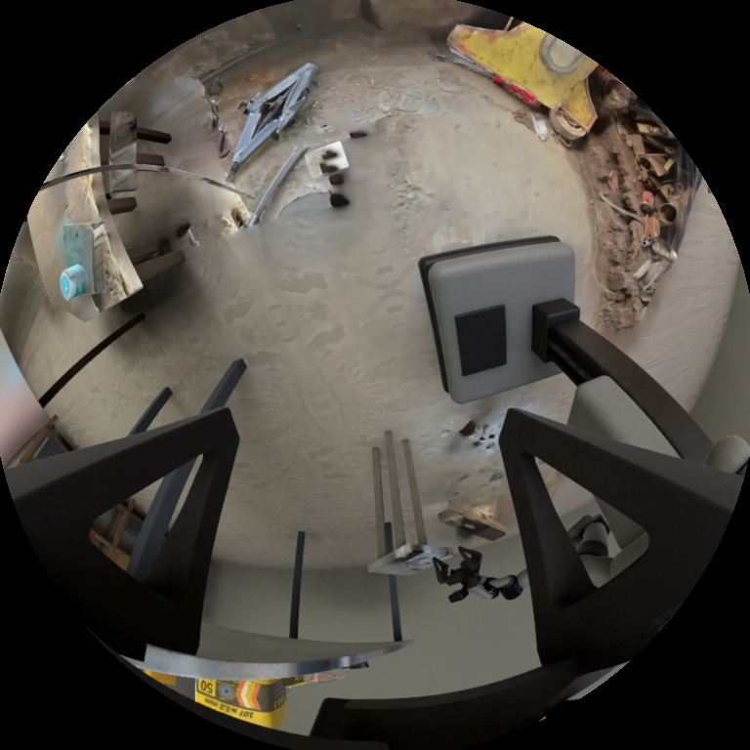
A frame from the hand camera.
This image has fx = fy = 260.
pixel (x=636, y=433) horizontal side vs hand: Right
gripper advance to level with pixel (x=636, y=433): 117 mm
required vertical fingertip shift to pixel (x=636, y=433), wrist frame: Down by 139 mm
